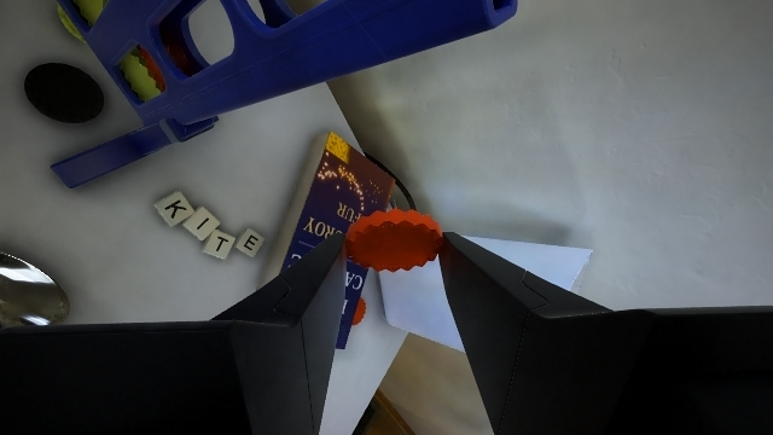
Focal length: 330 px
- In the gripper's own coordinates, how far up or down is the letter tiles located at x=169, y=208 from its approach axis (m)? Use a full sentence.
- In the gripper frame, the vertical correction needed to align with the letter tiles located at x=169, y=208 is 0.036 meters down.
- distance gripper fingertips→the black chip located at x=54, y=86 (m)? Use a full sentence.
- The Euclidean distance from the gripper fingertips to the black chip located at x=54, y=86 is 0.218 meters.
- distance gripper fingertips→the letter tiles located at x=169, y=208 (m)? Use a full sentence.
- The Euclidean distance from the gripper fingertips to the letter tiles located at x=169, y=208 is 0.196 meters.
